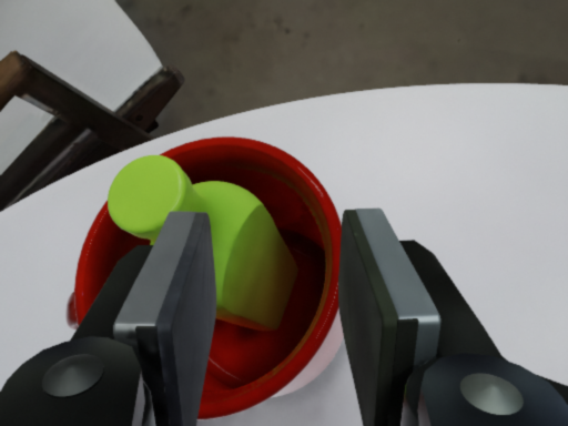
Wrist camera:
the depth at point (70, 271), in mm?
Approx. 260 millimetres

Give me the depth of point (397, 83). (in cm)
Approx. 110.7 centimetres

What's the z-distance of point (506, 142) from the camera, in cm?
Approx. 23.2 centimetres

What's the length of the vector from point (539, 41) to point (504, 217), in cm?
Approx. 104.0 centimetres

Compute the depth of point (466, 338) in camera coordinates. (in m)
Approx. 0.055 metres

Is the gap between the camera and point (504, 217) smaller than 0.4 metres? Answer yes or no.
Yes

